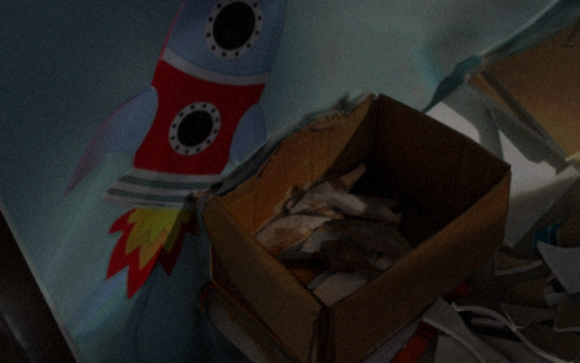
Input: Please identify which of the surface at [62, 214] and the curved scrap near [489, 318] is nearest the camera.
Output: the surface at [62, 214]
Input: How much distance lies between the curved scrap near [489, 318] and the surface at [218, 133], point to point?
Output: about 15.0 inches
Input: quick check: the surface at [234, 68] or the surface at [575, 238] closer to cam?
Output: the surface at [234, 68]
Input: Could you estimate how far the long curved white offcut near [448, 324] is from the camera?
Output: about 35.8 inches
